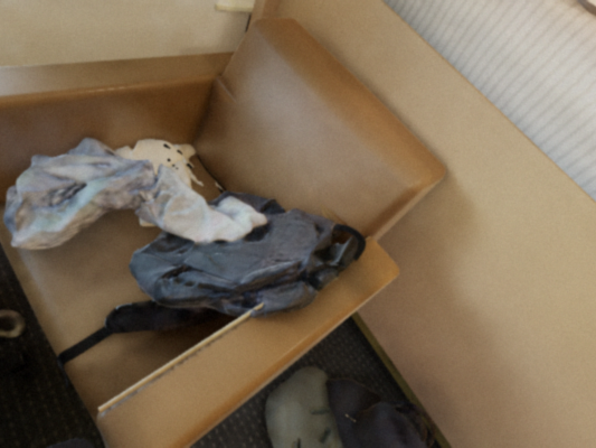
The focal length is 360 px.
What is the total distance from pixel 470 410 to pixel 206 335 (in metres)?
0.711

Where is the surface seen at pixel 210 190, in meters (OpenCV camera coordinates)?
(-0.244, -0.093, 1.018)

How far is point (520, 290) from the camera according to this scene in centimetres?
74.2

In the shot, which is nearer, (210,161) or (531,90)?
(531,90)

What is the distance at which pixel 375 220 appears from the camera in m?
0.770

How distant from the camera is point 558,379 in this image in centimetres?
73.4

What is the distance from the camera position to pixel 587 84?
0.573m

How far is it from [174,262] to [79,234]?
27.2cm

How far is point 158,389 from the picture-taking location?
50.0 centimetres

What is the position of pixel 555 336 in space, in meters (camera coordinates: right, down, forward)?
(0.521, 0.228, 0.714)

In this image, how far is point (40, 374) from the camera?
98.1 cm

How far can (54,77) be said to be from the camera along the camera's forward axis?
74.3 centimetres

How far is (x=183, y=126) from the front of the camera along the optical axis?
3.298 feet

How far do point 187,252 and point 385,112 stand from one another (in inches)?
21.10

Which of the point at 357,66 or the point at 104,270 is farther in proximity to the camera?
the point at 357,66

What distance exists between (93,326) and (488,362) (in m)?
0.885

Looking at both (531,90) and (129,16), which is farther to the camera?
(129,16)
